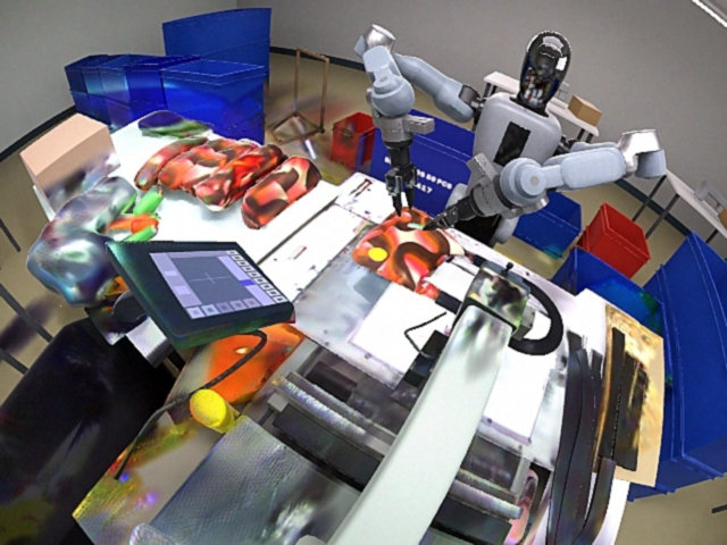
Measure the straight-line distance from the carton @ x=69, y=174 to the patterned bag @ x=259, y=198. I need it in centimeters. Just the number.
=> 82.1
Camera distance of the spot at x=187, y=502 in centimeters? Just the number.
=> 40.8
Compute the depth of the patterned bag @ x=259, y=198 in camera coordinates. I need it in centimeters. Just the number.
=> 86.6
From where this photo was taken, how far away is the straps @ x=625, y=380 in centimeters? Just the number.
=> 70.7
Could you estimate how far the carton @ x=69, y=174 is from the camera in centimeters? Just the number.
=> 80.3
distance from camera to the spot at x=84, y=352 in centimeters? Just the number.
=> 88.6
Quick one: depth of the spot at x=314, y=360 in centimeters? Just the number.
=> 68.3
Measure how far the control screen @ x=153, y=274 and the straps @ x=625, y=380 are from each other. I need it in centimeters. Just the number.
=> 122.8
